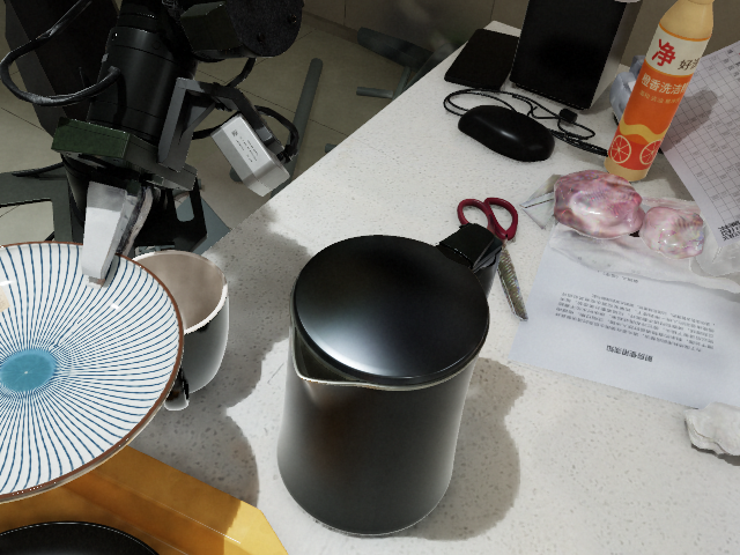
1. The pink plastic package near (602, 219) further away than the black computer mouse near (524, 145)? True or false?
False
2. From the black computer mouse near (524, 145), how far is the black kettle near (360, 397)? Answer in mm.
Around 532 mm, point to point.
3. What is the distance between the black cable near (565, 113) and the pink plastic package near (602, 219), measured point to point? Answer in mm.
I'd say 237 mm.
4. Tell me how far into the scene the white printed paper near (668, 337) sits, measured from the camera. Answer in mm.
That's 656 mm.
